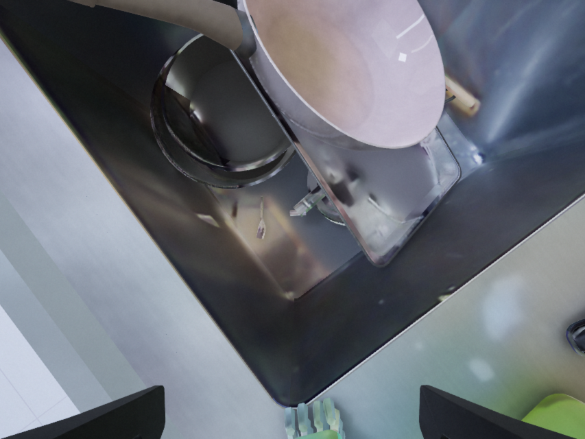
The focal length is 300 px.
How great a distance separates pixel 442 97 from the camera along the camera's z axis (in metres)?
0.43

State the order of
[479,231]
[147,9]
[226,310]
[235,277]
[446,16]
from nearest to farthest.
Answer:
1. [147,9]
2. [226,310]
3. [479,231]
4. [235,277]
5. [446,16]

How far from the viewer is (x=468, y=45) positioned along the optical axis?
1.382 ft

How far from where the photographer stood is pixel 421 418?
97 mm

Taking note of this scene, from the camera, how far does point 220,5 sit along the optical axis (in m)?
0.27

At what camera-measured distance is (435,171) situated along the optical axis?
52.6 centimetres

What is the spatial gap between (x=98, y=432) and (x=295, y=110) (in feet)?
1.00

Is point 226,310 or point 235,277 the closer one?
point 226,310

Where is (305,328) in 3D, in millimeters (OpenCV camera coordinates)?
(18, 145, 403)

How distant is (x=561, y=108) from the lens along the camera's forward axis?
36.6 centimetres

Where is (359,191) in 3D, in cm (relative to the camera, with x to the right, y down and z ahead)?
(9.6, -4.0, 43.0)

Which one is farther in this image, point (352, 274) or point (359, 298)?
point (352, 274)

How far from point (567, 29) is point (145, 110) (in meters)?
0.57

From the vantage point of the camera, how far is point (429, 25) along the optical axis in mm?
447

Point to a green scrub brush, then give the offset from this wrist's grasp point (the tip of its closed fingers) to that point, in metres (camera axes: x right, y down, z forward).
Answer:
(334, 424), offset (0.032, 0.095, 0.130)

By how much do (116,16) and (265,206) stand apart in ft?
1.07

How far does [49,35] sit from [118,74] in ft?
0.35

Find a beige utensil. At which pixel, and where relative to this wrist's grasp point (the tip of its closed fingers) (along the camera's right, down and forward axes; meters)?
(463, 95), offset (0.264, -0.251, 0.361)

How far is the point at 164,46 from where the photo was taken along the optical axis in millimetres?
446
